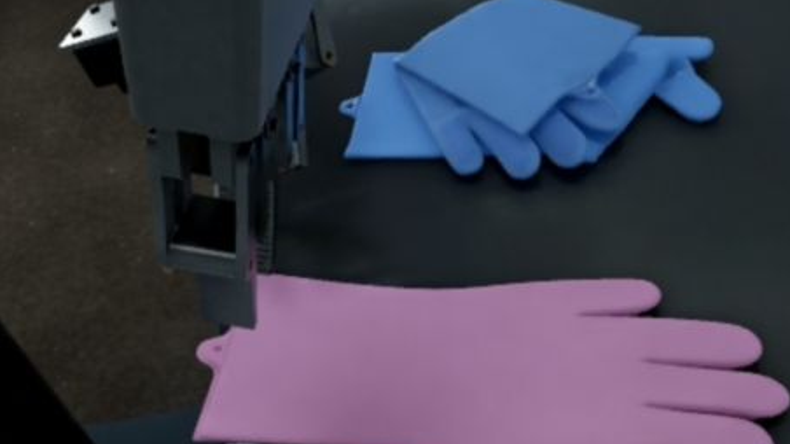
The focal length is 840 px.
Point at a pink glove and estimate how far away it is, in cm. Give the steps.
Location: (443, 385)
Opposite edges: (230, 332), (784, 410)
Apparent size = sqrt((784 - 230)^2 + (410 - 332)^2) = 559 px
Actual size: about 32.9 cm
Distance = focal length * actual size / apparent size = 840 * 32.9 / 559 = 49.4 cm
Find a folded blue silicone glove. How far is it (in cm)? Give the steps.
Location: (451, 79)
Opposite edges: (435, 138), (634, 24)
Apparent size = sqrt((634 - 435)^2 + (138 - 24)^2) = 229 px
Actual size: about 16.7 cm
Distance = focal length * actual size / apparent size = 840 * 16.7 / 229 = 61.3 cm
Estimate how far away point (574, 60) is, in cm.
62.4
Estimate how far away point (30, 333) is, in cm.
172.1
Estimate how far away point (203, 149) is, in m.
0.278
